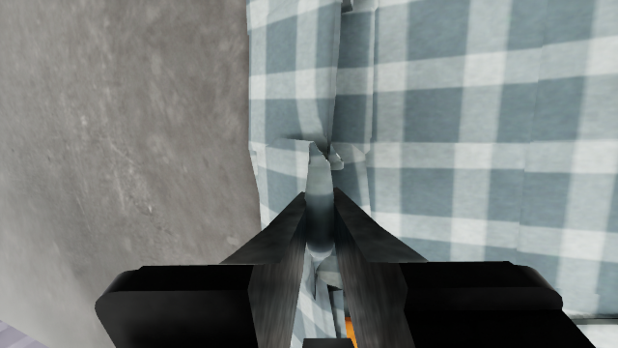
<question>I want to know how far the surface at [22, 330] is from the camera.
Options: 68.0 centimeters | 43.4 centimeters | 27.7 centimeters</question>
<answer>43.4 centimeters</answer>
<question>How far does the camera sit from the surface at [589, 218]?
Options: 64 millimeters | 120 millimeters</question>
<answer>120 millimeters</answer>
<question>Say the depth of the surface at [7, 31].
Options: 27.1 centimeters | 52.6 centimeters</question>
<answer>27.1 centimeters</answer>
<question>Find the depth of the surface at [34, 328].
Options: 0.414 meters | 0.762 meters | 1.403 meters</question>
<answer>0.414 meters</answer>
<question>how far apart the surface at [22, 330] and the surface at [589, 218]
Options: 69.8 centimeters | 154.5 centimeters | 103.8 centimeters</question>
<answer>69.8 centimeters</answer>
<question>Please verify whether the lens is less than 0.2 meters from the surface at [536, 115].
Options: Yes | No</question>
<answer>Yes</answer>
